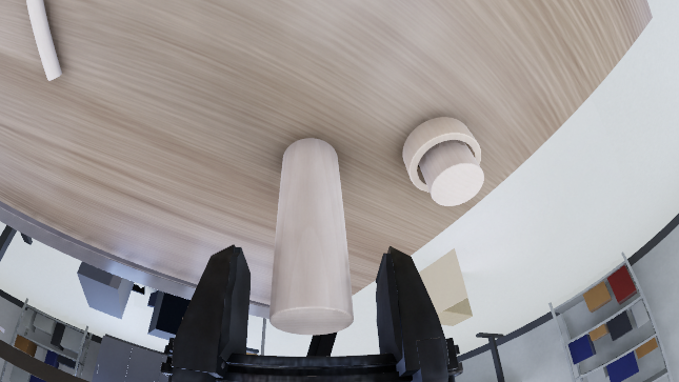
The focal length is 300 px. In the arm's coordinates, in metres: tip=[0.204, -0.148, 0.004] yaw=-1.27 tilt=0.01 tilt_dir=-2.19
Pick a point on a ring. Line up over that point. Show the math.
Ring: at (451, 132)
Going straight down, the gripper lands at: (311, 160)
Gap right in the image ≈ 0.066 m
Gap up in the image ≈ 0.031 m
Image right, in the arm's axes = (cos(yaw), sin(yaw)) = (cos(-1.27), sin(-1.27)) = (0.296, -0.955)
Image up, in the arm's axes = (-sin(yaw), cos(yaw)) = (0.955, 0.296)
Move = gap right × image right + gap up × image up = 0.066 × (0.296, -0.955) + 0.031 × (0.955, 0.296) = (0.049, -0.054) m
Goal = tip + move = (0.204, -0.148) + (0.049, -0.054) = (0.253, -0.202) m
Distance to move = √(0.049² + (-0.054)²) = 0.073 m
Already lined up (within 0.02 m)? 0.073 ≥ 0.02, so no
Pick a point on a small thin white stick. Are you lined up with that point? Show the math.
Small thin white stick: at (51, 54)
Going straight down, the gripper lands at: (311, 160)
Gap right in the image ≈ -0.133 m
Gap up in the image ≈ 0.082 m
Image right, in the arm's axes = (cos(yaw), sin(yaw)) = (cos(-1.27), sin(-1.27)) = (0.296, -0.955)
Image up, in the arm's axes = (-sin(yaw), cos(yaw)) = (0.955, 0.296)
Move = gap right × image right + gap up × image up = -0.133 × (0.296, -0.955) + 0.082 × (0.955, 0.296) = (0.039, 0.151) m
Goal = tip + move = (0.204, -0.148) + (0.039, 0.151) = (0.243, 0.003) m
Distance to move = √(0.039² + 0.151²) = 0.156 m
Lined up (within 0.02 m)? 0.156 ≥ 0.02, so no
